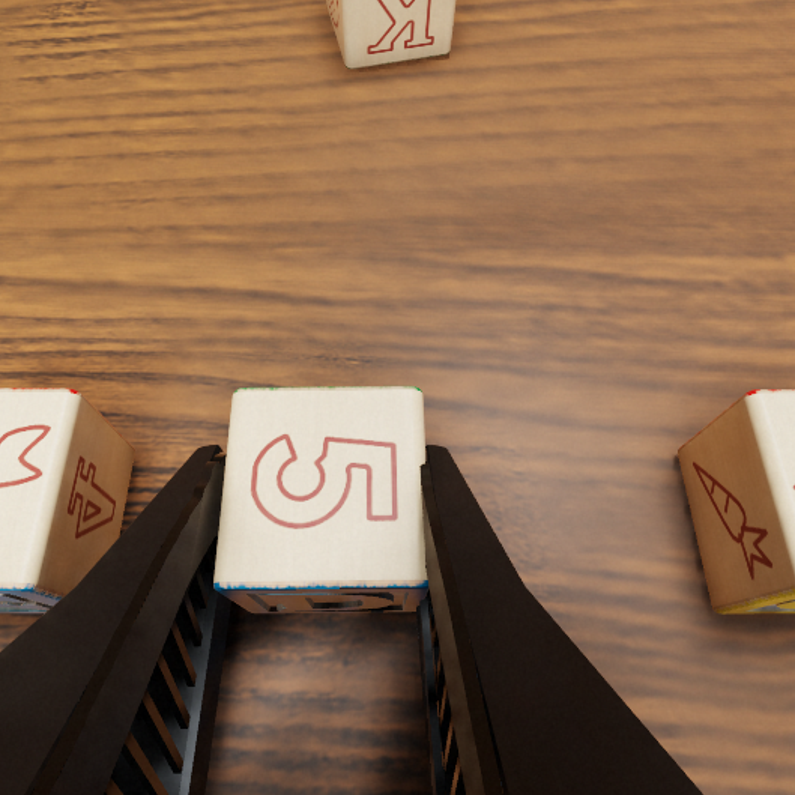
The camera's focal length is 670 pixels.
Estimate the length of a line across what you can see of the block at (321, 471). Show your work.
True size ≈ 3.8 cm
Opposite edges: (321, 386), (321, 612)
Size in pixels = 612 - 386 = 226 px
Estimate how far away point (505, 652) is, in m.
0.064
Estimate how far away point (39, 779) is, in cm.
5.2
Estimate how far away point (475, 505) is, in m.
0.089
